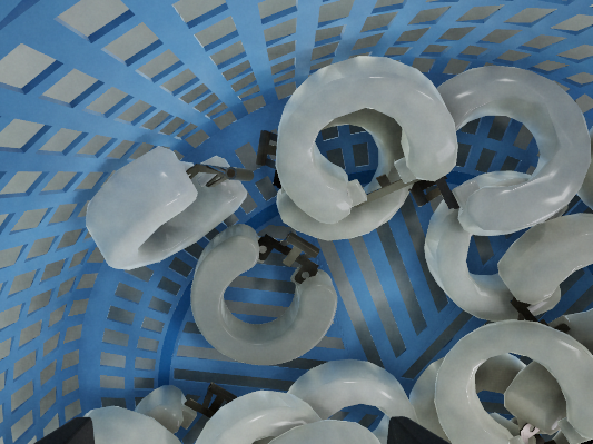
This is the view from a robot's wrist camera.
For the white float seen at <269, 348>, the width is 0.041m.
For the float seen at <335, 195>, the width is 0.039m.
